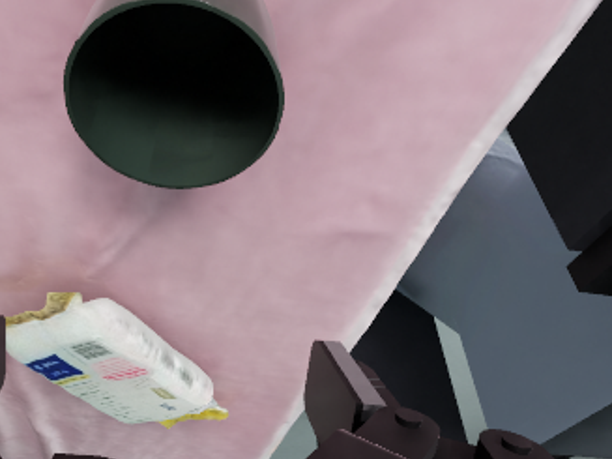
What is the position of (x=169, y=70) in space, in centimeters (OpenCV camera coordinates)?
(-6.3, -7.2, 23.3)

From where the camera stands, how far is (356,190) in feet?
1.02

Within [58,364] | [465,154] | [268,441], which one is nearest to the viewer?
[465,154]

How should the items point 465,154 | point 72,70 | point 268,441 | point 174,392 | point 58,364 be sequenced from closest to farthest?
point 72,70 < point 465,154 < point 58,364 < point 174,392 < point 268,441

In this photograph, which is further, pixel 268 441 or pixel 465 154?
pixel 268 441

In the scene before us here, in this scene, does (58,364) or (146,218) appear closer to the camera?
(146,218)

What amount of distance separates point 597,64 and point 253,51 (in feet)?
0.83

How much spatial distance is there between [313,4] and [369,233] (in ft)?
0.49

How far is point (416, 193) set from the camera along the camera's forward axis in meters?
0.32

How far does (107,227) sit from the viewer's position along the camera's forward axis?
1.034 feet

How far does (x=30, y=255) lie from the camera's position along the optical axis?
1.070 feet

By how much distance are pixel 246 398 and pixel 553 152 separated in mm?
331

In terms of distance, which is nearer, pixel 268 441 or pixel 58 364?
pixel 58 364

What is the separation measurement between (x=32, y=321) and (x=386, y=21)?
301 mm

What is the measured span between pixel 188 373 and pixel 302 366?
10.2 cm

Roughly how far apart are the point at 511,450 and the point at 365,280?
0.891 ft

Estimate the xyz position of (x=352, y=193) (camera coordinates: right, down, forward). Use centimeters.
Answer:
(2.4, -2.0, 31.4)

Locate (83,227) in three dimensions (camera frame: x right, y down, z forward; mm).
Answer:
(-144, -2, 314)

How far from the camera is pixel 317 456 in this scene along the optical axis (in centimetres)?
8.1

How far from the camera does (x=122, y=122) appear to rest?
207mm

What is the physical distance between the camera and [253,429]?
57.4 centimetres

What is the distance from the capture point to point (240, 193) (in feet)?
1.00

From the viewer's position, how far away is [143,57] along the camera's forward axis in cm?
22.6
